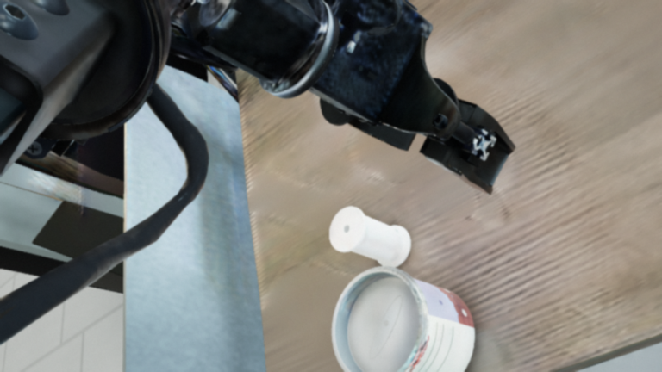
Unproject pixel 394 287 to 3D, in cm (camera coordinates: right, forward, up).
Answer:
(3.7, 36.4, -5.9)

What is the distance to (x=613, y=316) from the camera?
0.320 metres

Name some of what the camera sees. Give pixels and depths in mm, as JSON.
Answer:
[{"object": "white spool", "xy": [376, 240], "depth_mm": 401}]

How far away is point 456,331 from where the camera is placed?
1.158 feet

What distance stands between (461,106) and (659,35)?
6.98 inches

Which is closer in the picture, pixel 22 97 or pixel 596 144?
pixel 22 97

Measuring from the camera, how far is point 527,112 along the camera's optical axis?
1.287 feet

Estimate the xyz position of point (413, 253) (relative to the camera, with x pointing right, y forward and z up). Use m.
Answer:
(0.056, 0.420, -0.046)

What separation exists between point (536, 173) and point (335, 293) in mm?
170

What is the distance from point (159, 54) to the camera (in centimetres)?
12.4

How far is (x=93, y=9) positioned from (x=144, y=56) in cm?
1.3

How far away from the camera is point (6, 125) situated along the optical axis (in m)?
0.083

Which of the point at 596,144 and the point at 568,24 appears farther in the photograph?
the point at 568,24

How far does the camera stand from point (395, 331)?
354 millimetres

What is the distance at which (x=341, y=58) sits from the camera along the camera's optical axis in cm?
23.4

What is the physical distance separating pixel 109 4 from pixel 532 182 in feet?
1.011

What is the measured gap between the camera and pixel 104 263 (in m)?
0.106

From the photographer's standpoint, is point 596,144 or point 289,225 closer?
point 596,144
